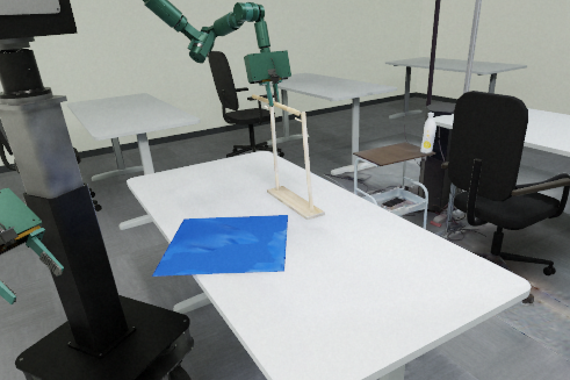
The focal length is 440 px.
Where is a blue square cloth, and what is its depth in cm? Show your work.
Pixel: (265, 245)
Edge pixels: (168, 247), (286, 243)
Size in pixels = sqrt((286 - 168)^2 + (247 - 243)^2) = 118 px
Physical size ≈ 39.8 cm
Depth = focal length * physical size / size in pixels = 440 * 39.8 / 118 = 148.4 cm
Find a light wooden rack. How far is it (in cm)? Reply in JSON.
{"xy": [287, 199], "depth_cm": 176.1}
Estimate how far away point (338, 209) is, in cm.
168.1
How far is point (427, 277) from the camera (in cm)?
124.1
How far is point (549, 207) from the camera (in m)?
2.267
